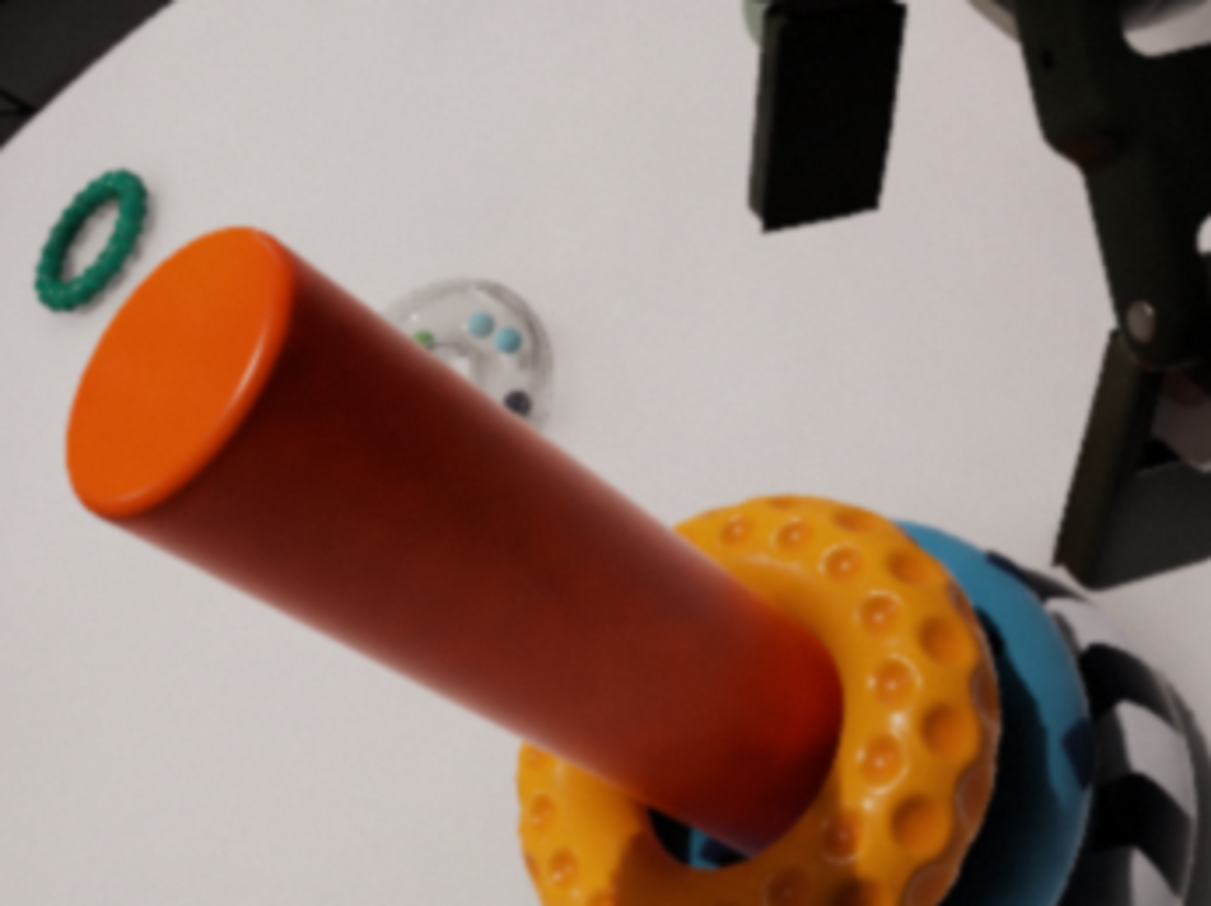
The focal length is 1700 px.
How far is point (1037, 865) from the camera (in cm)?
26.1
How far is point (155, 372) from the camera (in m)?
0.205
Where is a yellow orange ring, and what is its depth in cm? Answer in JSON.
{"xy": [792, 897], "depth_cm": 25.3}
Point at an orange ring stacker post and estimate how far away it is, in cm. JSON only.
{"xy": [344, 453], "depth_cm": 20.1}
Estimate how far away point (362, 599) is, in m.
0.214
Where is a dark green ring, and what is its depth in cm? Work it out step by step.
Pixel: (68, 229)
Edges: (43, 304), (141, 178)
Apparent span = sqrt((141 - 43)^2 + (304 - 178)^2) = 160 px
Actual span: about 6.3 cm
Depth = focal length * actual span / apparent span = 1700 * 6.3 / 160 = 66.9 cm
